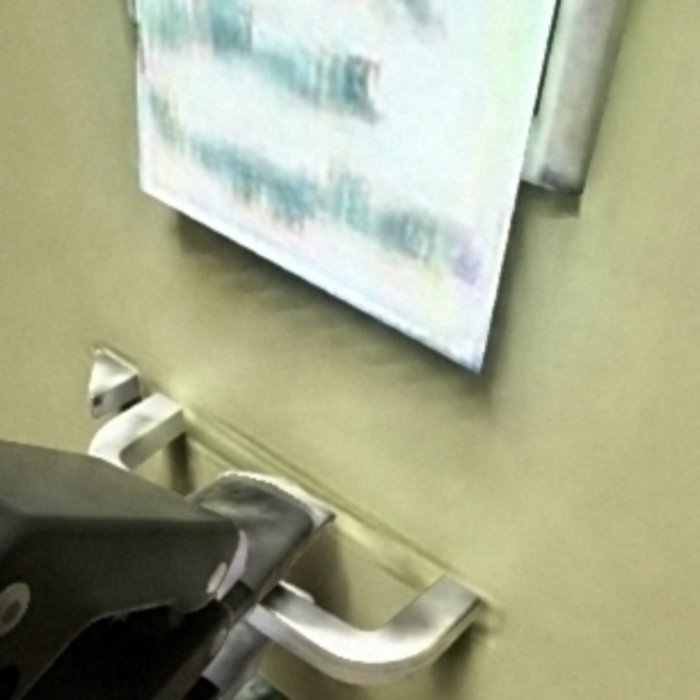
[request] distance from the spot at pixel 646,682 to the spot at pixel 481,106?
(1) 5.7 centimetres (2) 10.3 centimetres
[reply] 2
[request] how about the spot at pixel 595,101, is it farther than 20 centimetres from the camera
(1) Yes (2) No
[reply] 2
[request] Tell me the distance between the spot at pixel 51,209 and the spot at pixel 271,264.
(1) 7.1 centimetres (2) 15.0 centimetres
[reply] 1
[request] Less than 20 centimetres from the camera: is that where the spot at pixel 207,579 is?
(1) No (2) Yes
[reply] 2
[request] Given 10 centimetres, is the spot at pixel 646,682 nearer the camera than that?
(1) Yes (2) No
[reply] 2
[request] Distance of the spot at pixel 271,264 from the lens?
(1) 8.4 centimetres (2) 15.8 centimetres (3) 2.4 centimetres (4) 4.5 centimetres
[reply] 2
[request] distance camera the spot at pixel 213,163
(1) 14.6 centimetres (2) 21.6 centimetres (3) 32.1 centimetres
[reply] 1
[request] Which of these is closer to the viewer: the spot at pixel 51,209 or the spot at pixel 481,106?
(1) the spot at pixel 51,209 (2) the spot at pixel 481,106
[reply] 2
